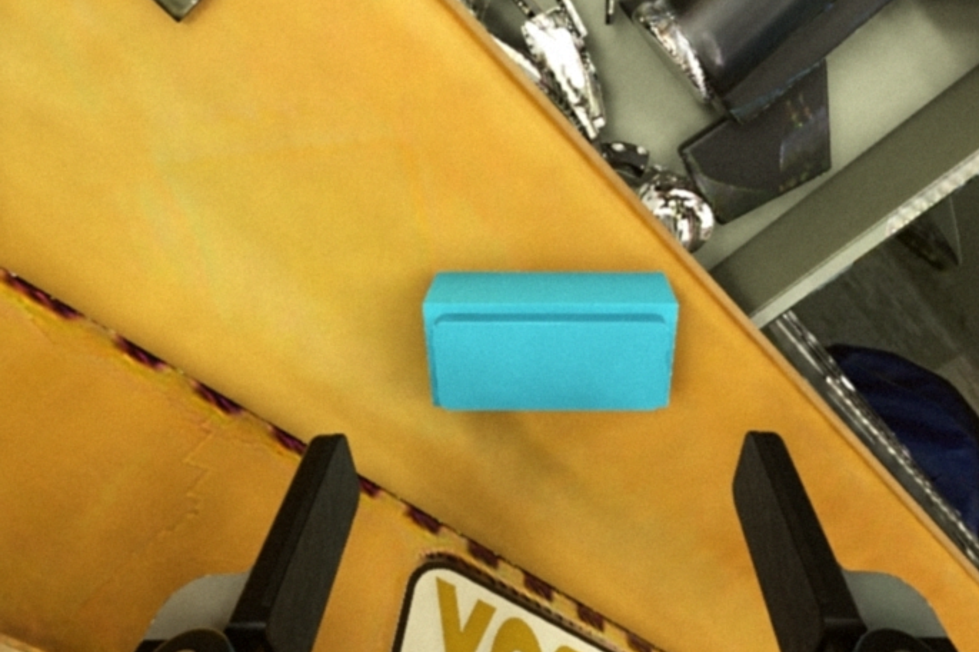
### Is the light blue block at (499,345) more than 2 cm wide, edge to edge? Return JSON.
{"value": true}

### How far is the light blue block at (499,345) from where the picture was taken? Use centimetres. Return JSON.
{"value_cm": 13.8}

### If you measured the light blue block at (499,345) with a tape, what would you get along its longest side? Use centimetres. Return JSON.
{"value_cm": 6.1}

